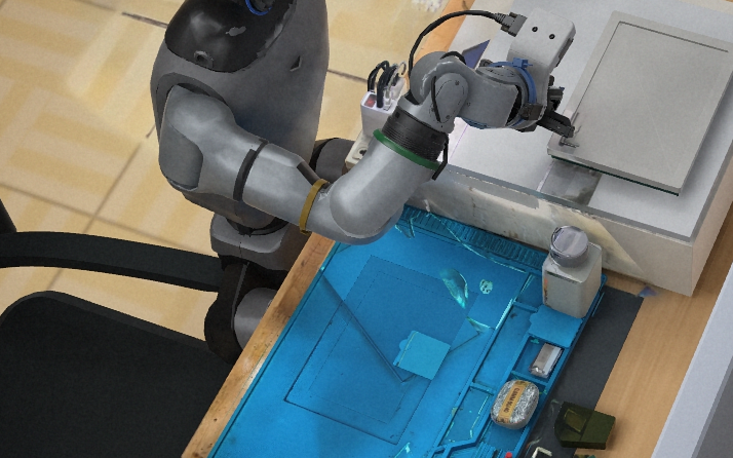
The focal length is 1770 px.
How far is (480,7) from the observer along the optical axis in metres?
2.119

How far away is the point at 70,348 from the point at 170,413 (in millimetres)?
181

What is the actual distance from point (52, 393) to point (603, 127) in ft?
2.872

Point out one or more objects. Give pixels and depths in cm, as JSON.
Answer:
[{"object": "dark green box", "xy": [586, 434], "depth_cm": 183.5}, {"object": "silver metal blade", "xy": [545, 352], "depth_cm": 190.2}, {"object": "white plastic bottle", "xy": [572, 301], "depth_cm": 188.8}]

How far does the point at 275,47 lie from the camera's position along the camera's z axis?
1.809 m

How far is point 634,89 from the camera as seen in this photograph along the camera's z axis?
75.31 inches

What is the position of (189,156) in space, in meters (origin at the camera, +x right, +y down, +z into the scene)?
(-0.174, -0.071, 1.740)

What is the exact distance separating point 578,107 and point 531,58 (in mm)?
163

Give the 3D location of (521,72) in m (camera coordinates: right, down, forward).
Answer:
(0.152, -0.154, 1.741)

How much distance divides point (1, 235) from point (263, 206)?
0.770 m

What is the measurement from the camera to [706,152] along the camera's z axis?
1881mm

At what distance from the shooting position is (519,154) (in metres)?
1.910

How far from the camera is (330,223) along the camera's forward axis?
1.721 meters

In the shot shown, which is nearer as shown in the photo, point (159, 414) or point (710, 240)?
point (710, 240)

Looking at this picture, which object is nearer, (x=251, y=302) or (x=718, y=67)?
(x=718, y=67)

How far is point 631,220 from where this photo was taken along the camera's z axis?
6.064 ft

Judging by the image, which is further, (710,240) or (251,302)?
(251,302)

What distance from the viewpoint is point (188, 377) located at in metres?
2.338
